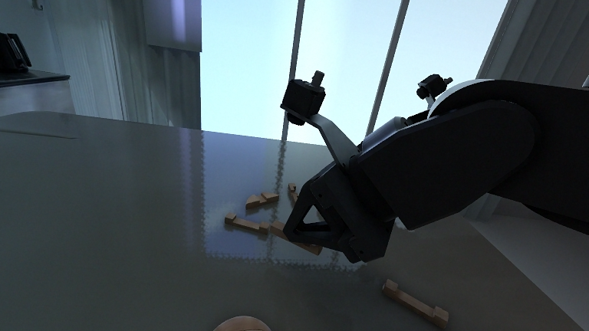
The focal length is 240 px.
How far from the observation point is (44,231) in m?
0.257

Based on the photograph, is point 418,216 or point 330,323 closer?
point 418,216

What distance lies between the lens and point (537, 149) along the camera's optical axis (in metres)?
0.113

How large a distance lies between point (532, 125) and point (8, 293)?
0.369 meters

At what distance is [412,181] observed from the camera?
0.142 metres

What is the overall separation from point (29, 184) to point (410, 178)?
0.462 metres

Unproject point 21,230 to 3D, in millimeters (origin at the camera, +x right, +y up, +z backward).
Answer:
(-286, -68, -255)

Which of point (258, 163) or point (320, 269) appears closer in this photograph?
point (320, 269)

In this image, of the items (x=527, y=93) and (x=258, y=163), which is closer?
(x=527, y=93)

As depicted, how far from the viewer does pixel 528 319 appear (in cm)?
24.1

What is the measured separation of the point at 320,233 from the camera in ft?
0.726

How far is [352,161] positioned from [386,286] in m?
0.143

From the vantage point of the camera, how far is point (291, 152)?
22.43 inches

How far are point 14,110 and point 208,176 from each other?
1.065m

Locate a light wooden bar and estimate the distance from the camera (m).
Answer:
(276, 228), 0.253 m

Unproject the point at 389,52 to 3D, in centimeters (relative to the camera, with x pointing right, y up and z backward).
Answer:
(59.1, 70.6, -152.0)

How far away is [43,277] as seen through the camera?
21.2 cm

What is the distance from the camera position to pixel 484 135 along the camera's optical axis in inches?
4.68
